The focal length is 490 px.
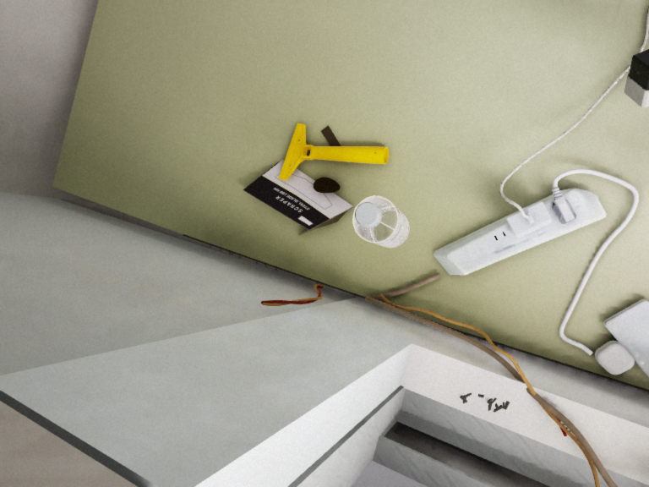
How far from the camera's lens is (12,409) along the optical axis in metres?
0.292

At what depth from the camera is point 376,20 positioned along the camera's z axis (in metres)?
0.844

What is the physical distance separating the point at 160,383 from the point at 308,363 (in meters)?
0.161

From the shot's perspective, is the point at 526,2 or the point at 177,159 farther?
the point at 177,159

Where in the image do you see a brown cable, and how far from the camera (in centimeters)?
(490, 351), 65.6 centimeters

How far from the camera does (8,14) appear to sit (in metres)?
1.079

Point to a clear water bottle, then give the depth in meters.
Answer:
(392, 236), 0.676 meters

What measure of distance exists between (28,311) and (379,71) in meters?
0.642

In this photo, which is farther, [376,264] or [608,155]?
[376,264]

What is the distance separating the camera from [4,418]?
281 mm

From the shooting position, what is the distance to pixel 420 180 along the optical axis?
31.72 inches

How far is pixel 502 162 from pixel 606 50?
20.6 cm

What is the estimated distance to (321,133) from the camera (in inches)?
34.70

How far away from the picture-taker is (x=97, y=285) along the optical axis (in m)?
0.592

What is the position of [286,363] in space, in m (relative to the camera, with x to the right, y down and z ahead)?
(-0.037, 0.114, 0.469)

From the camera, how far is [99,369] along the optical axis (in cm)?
35.9

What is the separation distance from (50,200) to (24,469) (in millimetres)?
1138

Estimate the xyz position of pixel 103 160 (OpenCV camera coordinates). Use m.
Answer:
(-0.497, -0.187, 1.101)

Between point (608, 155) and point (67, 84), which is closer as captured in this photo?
point (608, 155)
